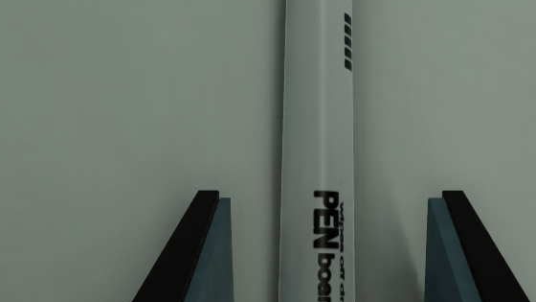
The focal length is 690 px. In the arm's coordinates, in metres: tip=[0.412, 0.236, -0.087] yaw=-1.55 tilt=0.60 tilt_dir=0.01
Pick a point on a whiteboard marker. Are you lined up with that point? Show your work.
Whiteboard marker: at (326, 223)
Spot straight below the gripper: (330, 262)
Error right in the picture ≈ -0.001 m
Error up in the picture ≈ 0.008 m
Picture right, in the arm's axes = (cos(yaw), sin(yaw)) = (cos(-1.55), sin(-1.55)) = (0.021, -1.000)
Picture up, in the arm's axes = (-sin(yaw), cos(yaw)) = (1.000, 0.021)
Move = error right × picture right + error up × picture up = -0.001 × (0.021, -1.000) + 0.008 × (1.000, 0.021) = (0.008, 0.001) m
New position = tip + move = (0.412, 0.236) + (0.008, 0.001) = (0.420, 0.237) m
Distance to move = √(0.008² + 0.001²) = 0.008 m
Lined up (within 0.02 m)? 0.008 < 0.02, so yes
